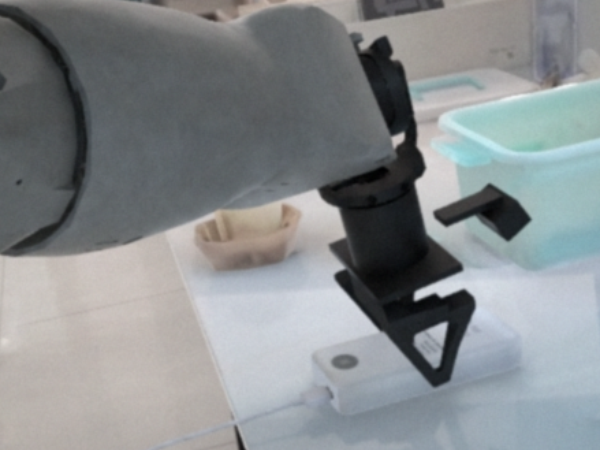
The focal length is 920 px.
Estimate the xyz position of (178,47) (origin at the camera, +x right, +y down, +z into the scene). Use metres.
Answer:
(-0.049, -0.071, 0.375)

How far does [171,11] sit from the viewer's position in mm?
407

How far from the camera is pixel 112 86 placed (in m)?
0.334

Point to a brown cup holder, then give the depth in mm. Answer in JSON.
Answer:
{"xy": [274, 250], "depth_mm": 936}

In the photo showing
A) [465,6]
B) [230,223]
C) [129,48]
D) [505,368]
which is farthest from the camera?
[465,6]

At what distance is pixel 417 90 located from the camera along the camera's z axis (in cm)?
144.0

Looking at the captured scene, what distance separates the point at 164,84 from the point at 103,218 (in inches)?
2.24

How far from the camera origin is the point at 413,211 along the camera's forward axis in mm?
640

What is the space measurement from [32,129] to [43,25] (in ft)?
0.165

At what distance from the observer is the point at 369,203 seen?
24.61 inches

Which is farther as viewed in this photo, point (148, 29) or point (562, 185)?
point (562, 185)

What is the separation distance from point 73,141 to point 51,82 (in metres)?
0.022

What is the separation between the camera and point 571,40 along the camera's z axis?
1.425m

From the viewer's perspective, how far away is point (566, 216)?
2.738 ft

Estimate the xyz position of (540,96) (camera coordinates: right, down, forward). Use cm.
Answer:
(25.1, -13.3, 96.5)

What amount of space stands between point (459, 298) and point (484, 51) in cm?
99.1

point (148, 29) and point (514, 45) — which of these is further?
point (514, 45)

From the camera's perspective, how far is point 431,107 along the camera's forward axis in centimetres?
135.8
